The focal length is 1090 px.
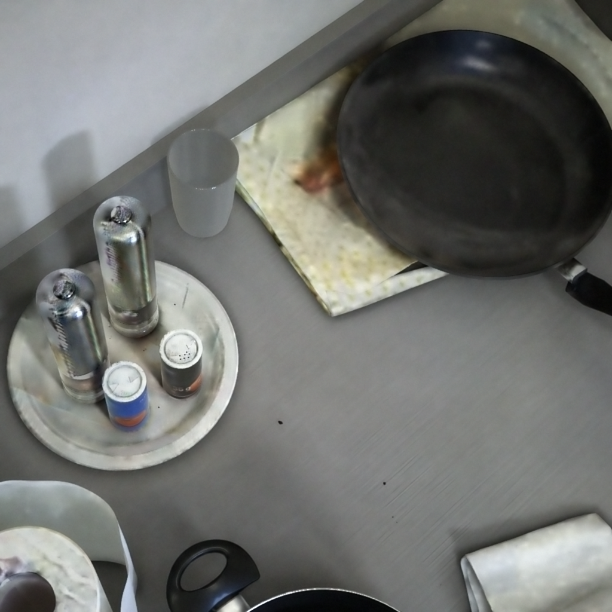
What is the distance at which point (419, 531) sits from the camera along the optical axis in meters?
1.07

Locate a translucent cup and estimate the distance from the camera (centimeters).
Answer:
[195, 161], 114.6 centimeters

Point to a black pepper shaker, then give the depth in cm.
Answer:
(184, 373), 103.6 cm

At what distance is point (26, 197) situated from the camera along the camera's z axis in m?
1.01

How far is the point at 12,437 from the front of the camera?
107.3cm

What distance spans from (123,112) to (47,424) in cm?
31.0

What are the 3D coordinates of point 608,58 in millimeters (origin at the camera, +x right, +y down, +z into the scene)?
(366, -300, 1324)

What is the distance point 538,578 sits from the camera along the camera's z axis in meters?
1.05

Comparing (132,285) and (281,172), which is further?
(281,172)

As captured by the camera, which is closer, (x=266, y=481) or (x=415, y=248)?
(x=266, y=481)

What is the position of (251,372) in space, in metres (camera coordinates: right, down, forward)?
(-0.056, 0.068, 1.123)

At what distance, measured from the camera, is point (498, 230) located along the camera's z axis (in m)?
1.21

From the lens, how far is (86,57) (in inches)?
35.91

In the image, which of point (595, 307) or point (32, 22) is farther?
point (595, 307)

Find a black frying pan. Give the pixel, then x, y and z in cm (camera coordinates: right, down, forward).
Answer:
(444, 107), at (16.2, -23.1, 126.9)

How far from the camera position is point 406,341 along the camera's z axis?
45.39 inches

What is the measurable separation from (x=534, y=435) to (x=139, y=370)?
1.347 ft

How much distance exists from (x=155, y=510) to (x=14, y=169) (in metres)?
0.35

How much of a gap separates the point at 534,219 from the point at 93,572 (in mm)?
679

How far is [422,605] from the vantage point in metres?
1.04

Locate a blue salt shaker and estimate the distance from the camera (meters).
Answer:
[129,385], 1.010 meters
